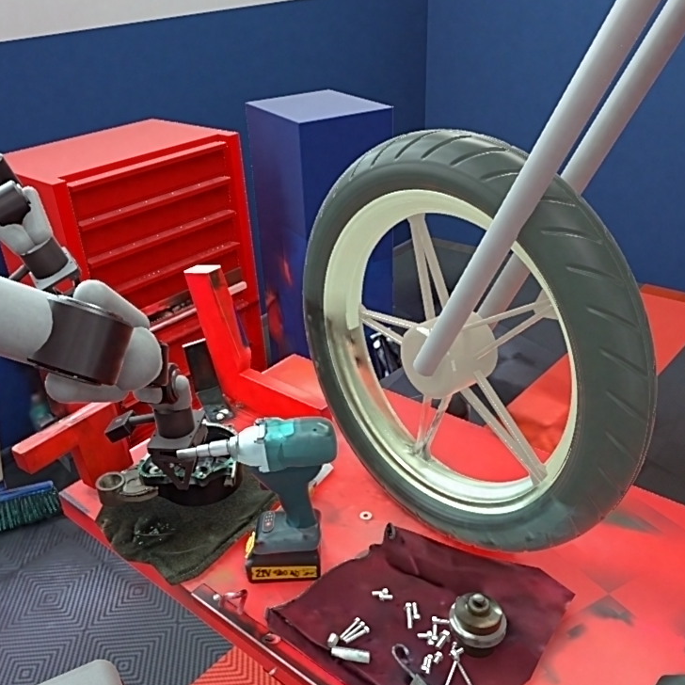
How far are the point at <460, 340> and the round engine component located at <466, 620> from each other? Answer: 354 millimetres
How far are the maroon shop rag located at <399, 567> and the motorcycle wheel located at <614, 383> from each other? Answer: 430 millimetres
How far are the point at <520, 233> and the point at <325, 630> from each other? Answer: 560 millimetres
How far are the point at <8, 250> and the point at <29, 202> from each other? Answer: 1235 millimetres
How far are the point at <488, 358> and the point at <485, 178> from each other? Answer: 260 millimetres
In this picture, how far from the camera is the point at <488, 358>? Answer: 981 millimetres
